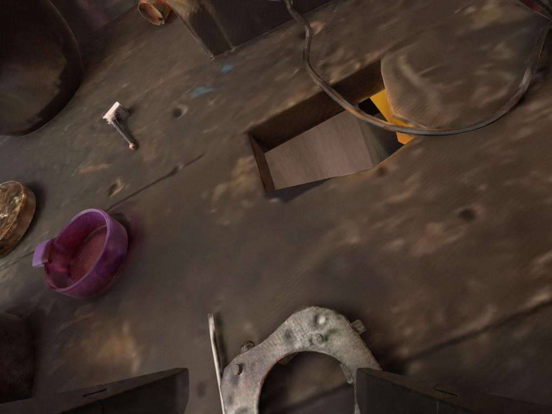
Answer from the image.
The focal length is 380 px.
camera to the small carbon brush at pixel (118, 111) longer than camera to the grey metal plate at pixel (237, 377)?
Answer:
yes
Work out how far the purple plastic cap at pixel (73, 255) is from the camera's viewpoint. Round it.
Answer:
Its depth is about 25 cm.
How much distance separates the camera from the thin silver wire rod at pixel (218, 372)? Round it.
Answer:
I'd estimate 17 cm.
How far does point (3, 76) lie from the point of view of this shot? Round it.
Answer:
Looks like 32 cm.
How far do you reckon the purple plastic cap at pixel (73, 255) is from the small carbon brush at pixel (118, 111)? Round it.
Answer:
Close to 13 cm.
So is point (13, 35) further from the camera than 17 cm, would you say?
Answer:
yes
